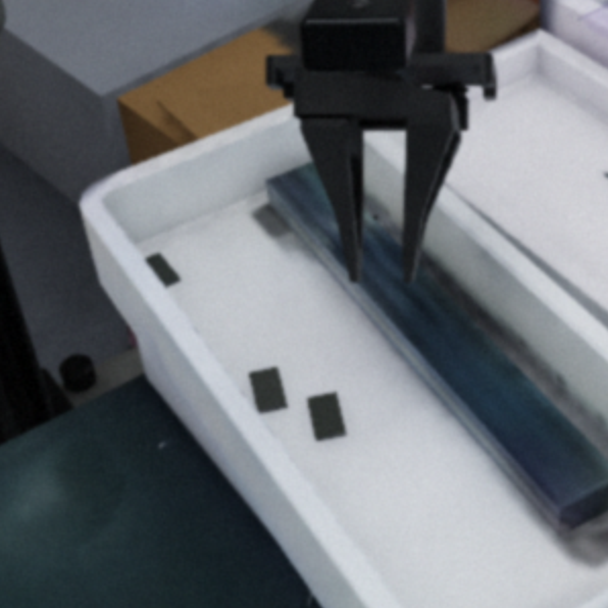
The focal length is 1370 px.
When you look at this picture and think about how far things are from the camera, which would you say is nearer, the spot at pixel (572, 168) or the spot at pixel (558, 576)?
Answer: Going with the spot at pixel (558, 576).
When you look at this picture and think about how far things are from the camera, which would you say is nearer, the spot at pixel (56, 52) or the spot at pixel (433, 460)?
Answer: Going with the spot at pixel (433, 460).
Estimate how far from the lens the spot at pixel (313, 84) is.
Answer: It's about 61 centimetres away.
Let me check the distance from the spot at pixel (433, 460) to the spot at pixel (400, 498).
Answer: 3 centimetres
